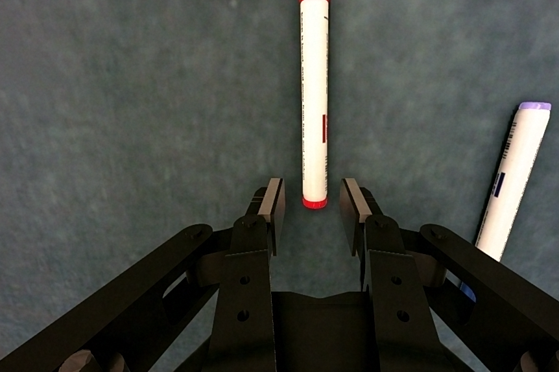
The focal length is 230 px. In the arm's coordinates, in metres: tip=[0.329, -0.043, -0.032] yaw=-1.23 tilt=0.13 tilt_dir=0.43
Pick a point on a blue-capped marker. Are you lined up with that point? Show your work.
Blue-capped marker: at (532, 132)
Going straight down, the gripper lands at: (312, 190)
Error right in the picture ≈ 0.123 m
Error up in the picture ≈ 0.035 m
Picture right, in the arm's axes = (cos(yaw), sin(yaw)) = (cos(-1.23), sin(-1.23)) = (0.334, -0.942)
Picture up, in the arm's axes = (-sin(yaw), cos(yaw)) = (0.942, 0.334)
Move = error right × picture right + error up × picture up = 0.123 × (0.334, -0.942) + 0.035 × (0.942, 0.334) = (0.074, -0.104) m
New position = tip + move = (0.329, -0.043) + (0.074, -0.104) = (0.403, -0.147) m
Length of the move = √(0.074² + (-0.104)²) = 0.128 m
Lined up (within 0.02 m)? 0.128 ≥ 0.02, so no
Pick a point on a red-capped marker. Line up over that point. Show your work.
Red-capped marker: at (312, 54)
Going straight down, the gripper lands at: (312, 190)
Error right in the picture ≈ -0.001 m
Error up in the picture ≈ 0.075 m
Picture right, in the arm's axes = (cos(yaw), sin(yaw)) = (cos(-1.23), sin(-1.23)) = (0.334, -0.942)
Picture up, in the arm's axes = (-sin(yaw), cos(yaw)) = (0.942, 0.334)
Move = error right × picture right + error up × picture up = -0.001 × (0.334, -0.942) + 0.075 × (0.942, 0.334) = (0.070, 0.026) m
New position = tip + move = (0.329, -0.043) + (0.070, 0.026) = (0.399, -0.017) m
Length of the move = √(0.070² + 0.026²) = 0.075 m
Lined up to begin with (within 0.02 m)? 0.075 ≥ 0.02, so no
